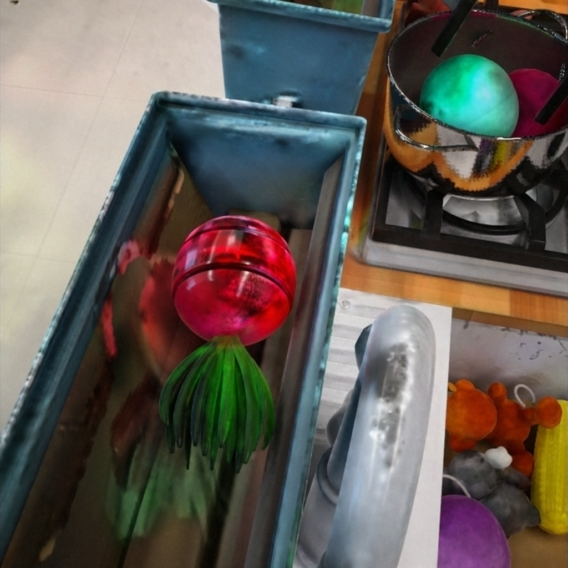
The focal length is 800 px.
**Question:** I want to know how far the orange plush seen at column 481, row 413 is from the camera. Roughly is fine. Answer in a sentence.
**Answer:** In this image, the depth of the orange plush seen at column 481, row 413 is roughly 52 centimeters.

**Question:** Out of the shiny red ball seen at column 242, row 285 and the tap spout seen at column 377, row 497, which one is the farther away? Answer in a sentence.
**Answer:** From the camera's viewpoint, the farther of the shiny red ball seen at column 242, row 285 and the tap spout seen at column 377, row 497 is the shiny red ball.

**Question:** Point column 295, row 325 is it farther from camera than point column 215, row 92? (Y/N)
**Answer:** N

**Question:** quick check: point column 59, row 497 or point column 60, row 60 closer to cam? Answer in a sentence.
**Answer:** Comparing point column 59, row 497 and point column 60, row 60, the smaller distance from the camera belongs to point column 59, row 497.

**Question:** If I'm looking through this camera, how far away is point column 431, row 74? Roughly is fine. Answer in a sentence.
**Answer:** The camera sees point column 431, row 74 at a depth of 48 centimeters.

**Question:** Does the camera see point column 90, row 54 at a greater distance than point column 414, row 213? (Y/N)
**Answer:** Y

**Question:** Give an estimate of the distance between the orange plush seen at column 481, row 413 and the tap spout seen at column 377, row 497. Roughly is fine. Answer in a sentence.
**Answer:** The vector from the orange plush seen at column 481, row 413 to the tap spout seen at column 377, row 497 has a length of 33 centimeters.

